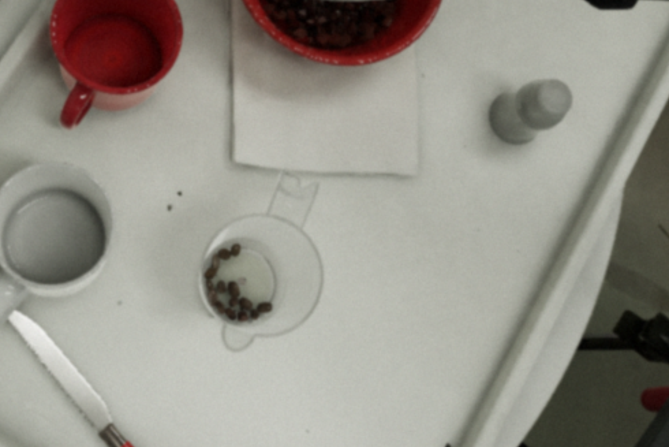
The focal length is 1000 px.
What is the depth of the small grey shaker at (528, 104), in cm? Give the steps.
Real size ≈ 3.6 cm
Edge pixels: (521, 87), (540, 132)
Size in the image = √((540 - 521)² + (132 - 87)²) = 49 px
Depth = focal length × real size / size in the image = 1000 × 3.6 / 49 = 73.5 cm
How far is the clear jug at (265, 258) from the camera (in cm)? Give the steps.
Real size ≈ 8.0 cm
Edge pixels: (200, 262), (320, 256)
Size in the image = √((320 - 200)² + (262 - 256)²) = 120 px
Depth = focal length × real size / size in the image = 1000 × 8.0 / 120 = 66.7 cm
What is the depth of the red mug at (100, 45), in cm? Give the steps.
Real size ≈ 8.9 cm
Edge pixels: (53, 51), (182, 37)
Size in the image = √((182 - 53)² + (51 - 37)²) = 130 px
Depth = focal length × real size / size in the image = 1000 × 8.9 / 130 = 68.5 cm
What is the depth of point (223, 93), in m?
0.768
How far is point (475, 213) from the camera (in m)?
0.772
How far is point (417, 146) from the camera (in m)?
0.772
